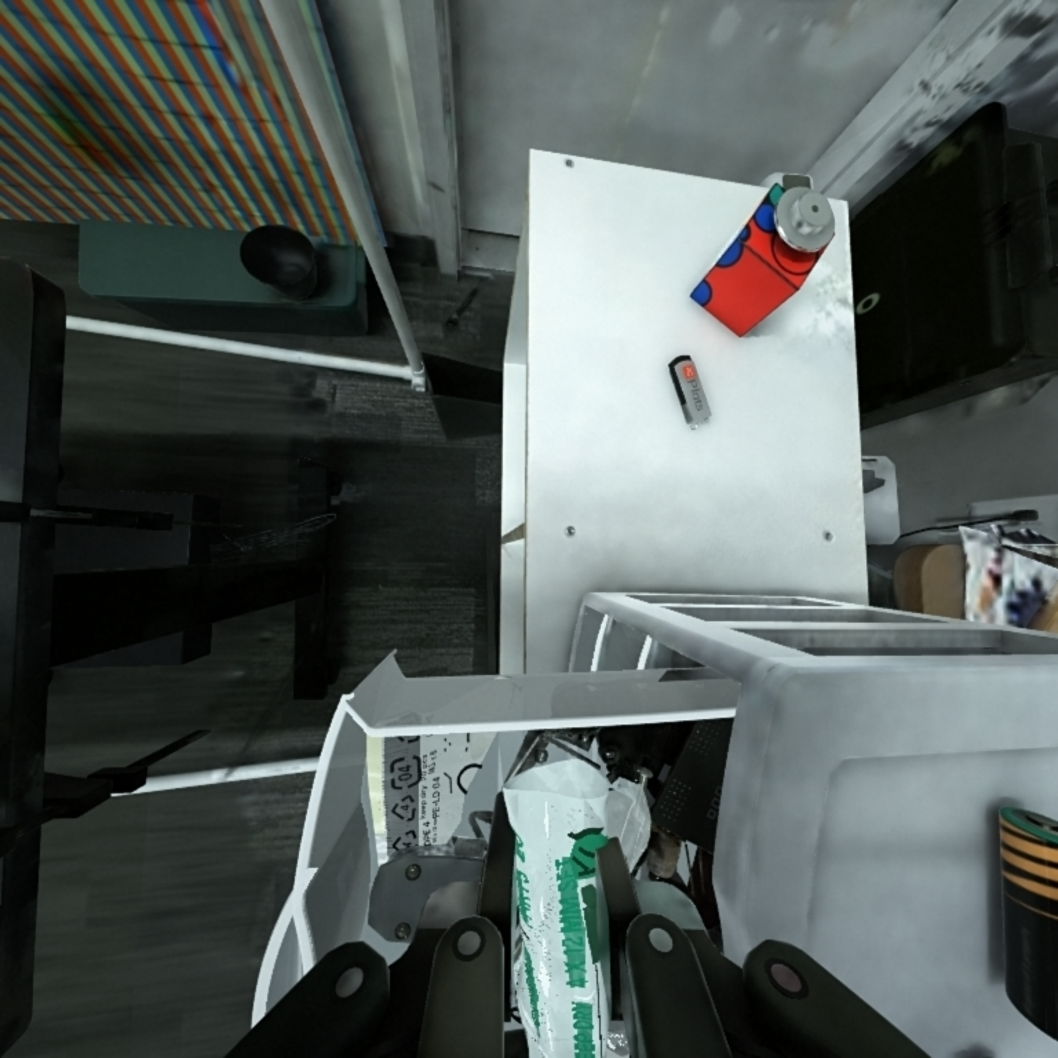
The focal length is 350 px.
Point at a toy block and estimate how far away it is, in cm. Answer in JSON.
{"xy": [748, 294], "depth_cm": 26.4}
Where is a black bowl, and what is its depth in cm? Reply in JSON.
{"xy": [292, 263], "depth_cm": 86.2}
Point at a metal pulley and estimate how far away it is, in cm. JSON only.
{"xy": [799, 214], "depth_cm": 22.5}
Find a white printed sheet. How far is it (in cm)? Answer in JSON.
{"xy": [1007, 582], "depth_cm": 41.1}
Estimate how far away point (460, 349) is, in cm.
112.0
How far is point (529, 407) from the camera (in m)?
0.271
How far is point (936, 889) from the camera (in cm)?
10.0
